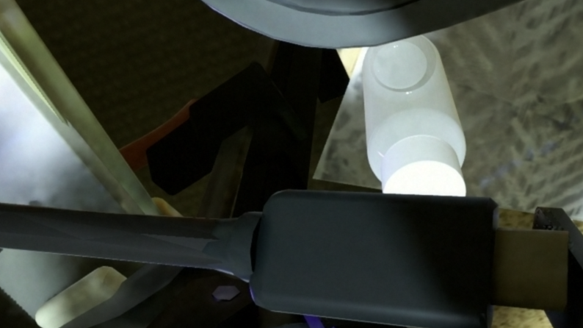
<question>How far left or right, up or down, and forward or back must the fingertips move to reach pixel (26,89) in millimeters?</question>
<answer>Left: 141 mm, up: 24 mm, forward: 75 mm</answer>
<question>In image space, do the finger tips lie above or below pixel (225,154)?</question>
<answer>Below</answer>
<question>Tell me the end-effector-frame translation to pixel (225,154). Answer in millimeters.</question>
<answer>Left: 83 mm, down: 26 mm, forward: 146 mm</answer>
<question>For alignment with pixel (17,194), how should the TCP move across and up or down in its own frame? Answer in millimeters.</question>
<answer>Left: 156 mm, down: 21 mm</answer>
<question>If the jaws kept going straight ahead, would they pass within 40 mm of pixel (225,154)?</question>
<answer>No</answer>
